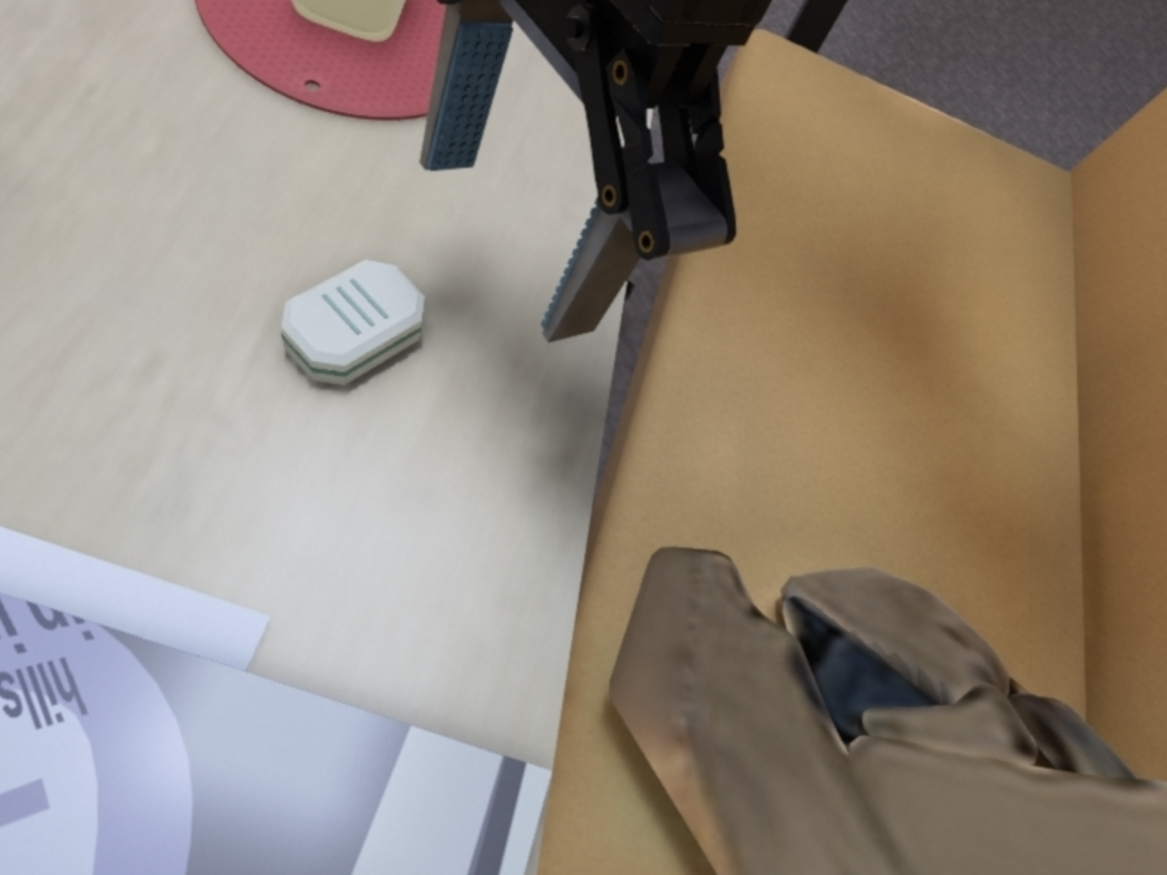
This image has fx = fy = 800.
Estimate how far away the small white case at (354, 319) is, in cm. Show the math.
Real size ≈ 6.7 cm
Endpoints: (292, 357), (413, 284)
Size in the image = √((413 − 292)² + (357 − 284)²) = 141 px
Distance from the camera = focal length × real size / size in the image = 800 × 6.7 / 141 = 38.0 cm
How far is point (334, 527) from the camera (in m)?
0.352
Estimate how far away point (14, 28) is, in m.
0.406
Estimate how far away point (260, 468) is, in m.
0.353
